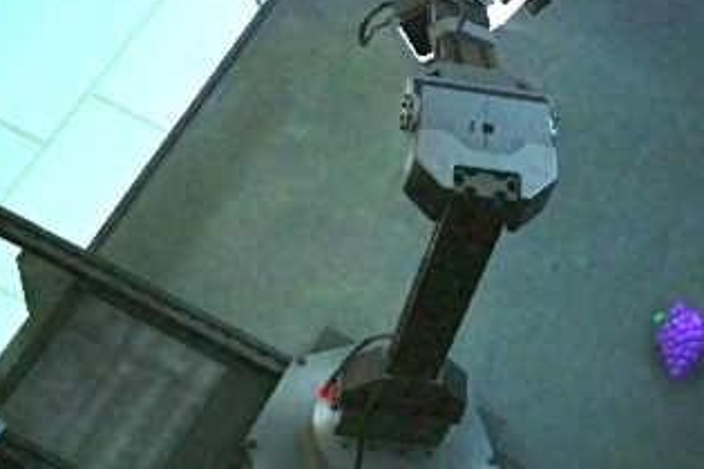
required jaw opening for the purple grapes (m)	0.05
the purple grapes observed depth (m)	1.42
